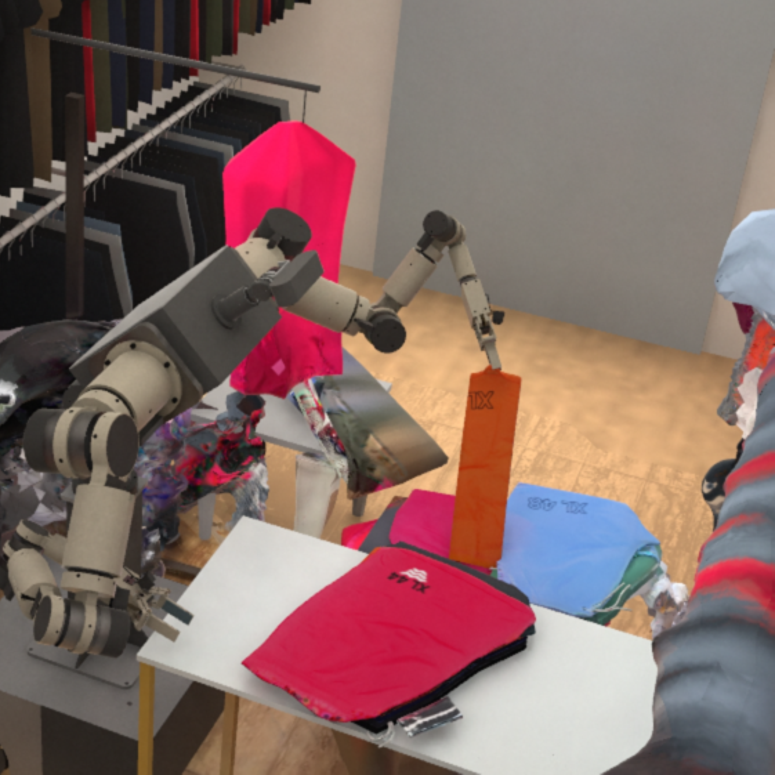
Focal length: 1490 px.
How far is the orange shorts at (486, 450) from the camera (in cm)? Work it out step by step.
Real size ≈ 42.2 cm
Endpoints: (474, 564), (496, 369)
Size in pixels = √((496 − 474)² + (564 − 369)²) = 196 px
Distance from the camera = focal length × real size / size in pixels = 1490 × 42.2 / 196 = 320.8 cm
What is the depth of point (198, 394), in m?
2.65
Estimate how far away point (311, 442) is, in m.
3.79
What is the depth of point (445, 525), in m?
3.30
